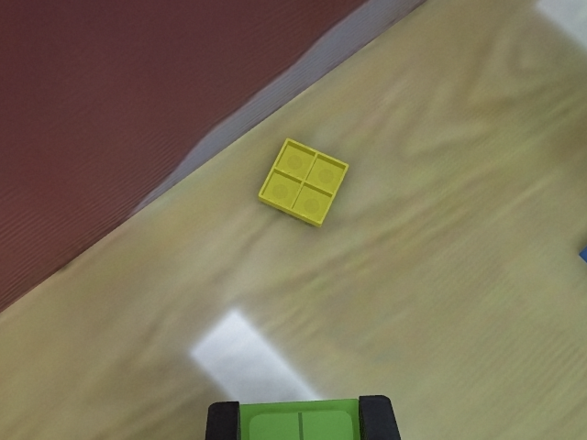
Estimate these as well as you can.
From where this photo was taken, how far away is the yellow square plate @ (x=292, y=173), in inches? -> 12.3 inches
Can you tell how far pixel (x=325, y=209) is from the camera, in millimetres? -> 308 millimetres
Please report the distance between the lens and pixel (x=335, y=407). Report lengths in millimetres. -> 174 millimetres
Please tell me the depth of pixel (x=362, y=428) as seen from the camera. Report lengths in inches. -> 6.6 inches
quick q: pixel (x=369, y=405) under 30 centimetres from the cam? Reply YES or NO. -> YES
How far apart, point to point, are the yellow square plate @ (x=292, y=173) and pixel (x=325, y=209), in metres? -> 0.023 metres
